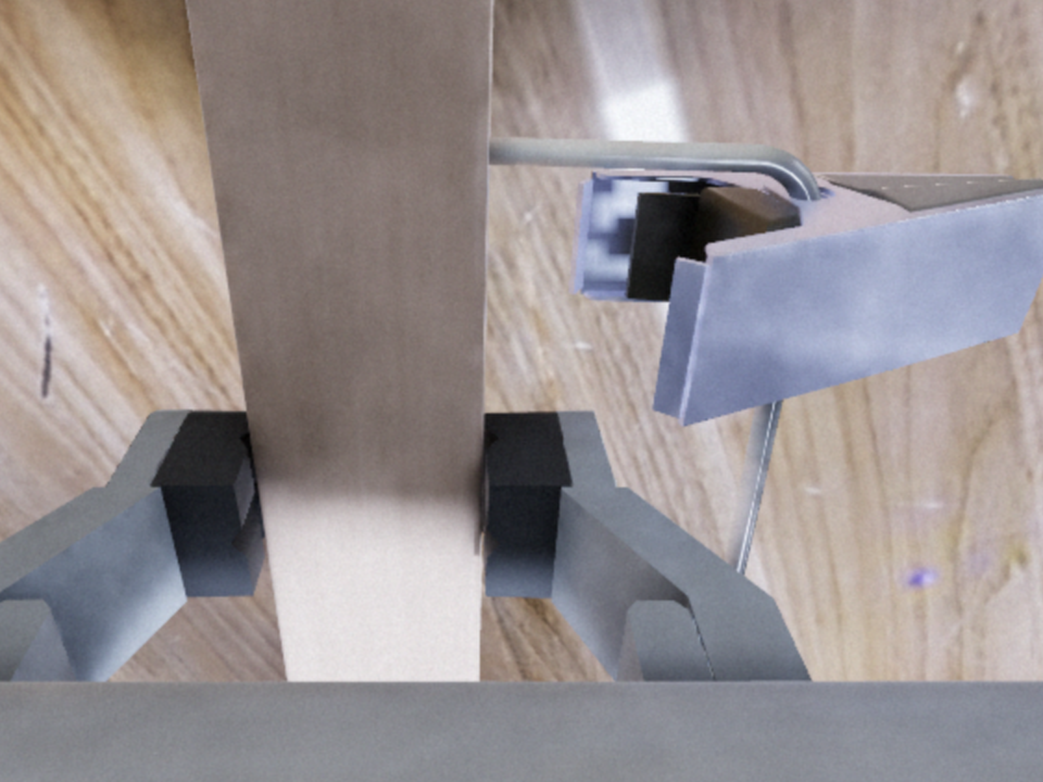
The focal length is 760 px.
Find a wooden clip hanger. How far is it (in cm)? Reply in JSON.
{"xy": [391, 86], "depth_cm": 7.0}
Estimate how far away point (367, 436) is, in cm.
9.0
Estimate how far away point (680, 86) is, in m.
0.173
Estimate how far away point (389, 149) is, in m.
0.073
